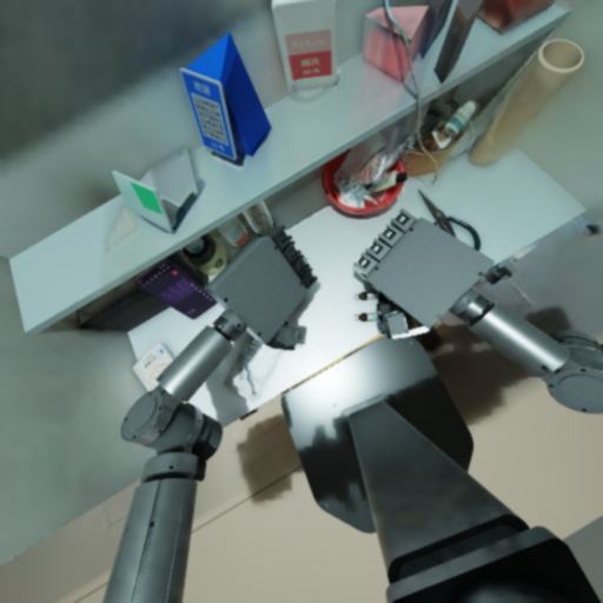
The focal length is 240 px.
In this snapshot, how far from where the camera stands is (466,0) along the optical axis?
311 mm

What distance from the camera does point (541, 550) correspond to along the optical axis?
0.187m

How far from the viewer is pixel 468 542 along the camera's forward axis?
8.91 inches

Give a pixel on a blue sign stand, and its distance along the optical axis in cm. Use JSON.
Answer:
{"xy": [219, 86], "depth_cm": 28.6}

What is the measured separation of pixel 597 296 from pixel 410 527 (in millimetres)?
1669

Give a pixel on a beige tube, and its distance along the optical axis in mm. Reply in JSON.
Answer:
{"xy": [539, 70], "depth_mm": 378}

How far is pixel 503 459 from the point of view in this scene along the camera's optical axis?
1081 mm

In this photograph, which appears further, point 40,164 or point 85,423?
point 85,423

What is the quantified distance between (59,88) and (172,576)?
1.736 ft

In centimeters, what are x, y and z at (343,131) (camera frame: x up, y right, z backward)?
(27.2, 6.7, -37.9)

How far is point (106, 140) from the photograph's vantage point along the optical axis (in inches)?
13.37

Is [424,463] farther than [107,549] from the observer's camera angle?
No

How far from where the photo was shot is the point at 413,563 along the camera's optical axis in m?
0.228

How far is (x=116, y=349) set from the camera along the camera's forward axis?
0.512 metres

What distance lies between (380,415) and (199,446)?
20.51 inches

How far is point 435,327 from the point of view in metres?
1.249

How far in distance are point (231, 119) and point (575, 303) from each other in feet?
5.660

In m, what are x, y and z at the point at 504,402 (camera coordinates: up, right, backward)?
(-0.481, 0.970, -1.132)

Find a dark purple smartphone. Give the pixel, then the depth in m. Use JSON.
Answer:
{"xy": [154, 283], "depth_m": 0.439}

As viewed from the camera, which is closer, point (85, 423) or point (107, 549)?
point (85, 423)
